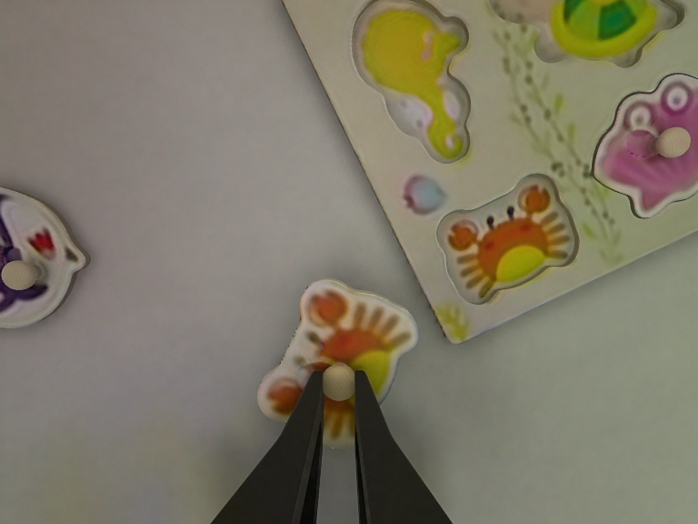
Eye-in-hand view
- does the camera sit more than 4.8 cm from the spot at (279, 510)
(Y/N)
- Y
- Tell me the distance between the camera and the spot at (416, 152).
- Seen from the camera, the spot at (416, 152) lies at a depth of 16.8 cm.
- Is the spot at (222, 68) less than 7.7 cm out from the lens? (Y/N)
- N
